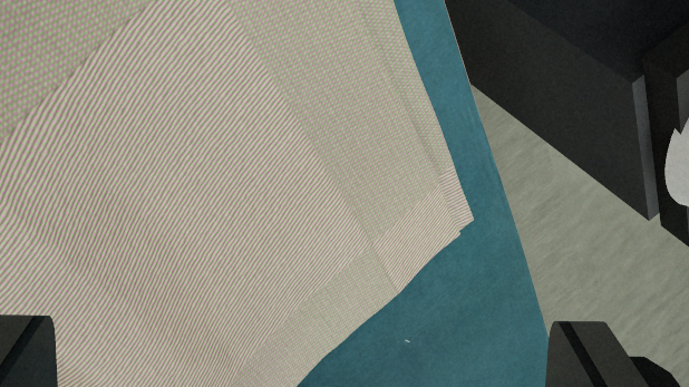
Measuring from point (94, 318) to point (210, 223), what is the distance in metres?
0.069

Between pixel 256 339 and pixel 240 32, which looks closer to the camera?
pixel 240 32

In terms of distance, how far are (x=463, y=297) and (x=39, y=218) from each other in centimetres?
31.4

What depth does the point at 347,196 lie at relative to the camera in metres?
0.540

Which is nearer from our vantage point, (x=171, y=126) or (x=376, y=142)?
(x=171, y=126)

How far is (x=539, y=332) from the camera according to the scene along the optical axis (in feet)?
2.428

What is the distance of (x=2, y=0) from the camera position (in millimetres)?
379

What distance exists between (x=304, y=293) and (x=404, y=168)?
0.083m

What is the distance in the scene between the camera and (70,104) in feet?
1.355

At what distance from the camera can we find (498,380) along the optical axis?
0.746 metres

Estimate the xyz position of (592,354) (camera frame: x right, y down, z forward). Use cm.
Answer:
(3.1, 2.0, 13.6)

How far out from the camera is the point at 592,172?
0.774 metres

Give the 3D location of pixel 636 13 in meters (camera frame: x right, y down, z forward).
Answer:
(0.184, -0.113, 0.674)

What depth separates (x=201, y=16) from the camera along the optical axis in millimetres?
435

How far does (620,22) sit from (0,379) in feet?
1.974

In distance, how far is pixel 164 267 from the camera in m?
0.485

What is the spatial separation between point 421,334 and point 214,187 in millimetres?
220

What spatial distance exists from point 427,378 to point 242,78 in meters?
0.299

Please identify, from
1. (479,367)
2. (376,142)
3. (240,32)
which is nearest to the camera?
(240,32)

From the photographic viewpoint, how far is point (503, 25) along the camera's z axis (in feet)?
2.445

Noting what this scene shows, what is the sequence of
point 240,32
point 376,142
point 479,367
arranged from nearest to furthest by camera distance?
point 240,32, point 376,142, point 479,367

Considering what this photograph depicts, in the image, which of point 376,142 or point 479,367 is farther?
point 479,367

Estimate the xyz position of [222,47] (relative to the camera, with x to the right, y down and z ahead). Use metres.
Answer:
(-0.051, -0.061, 0.450)
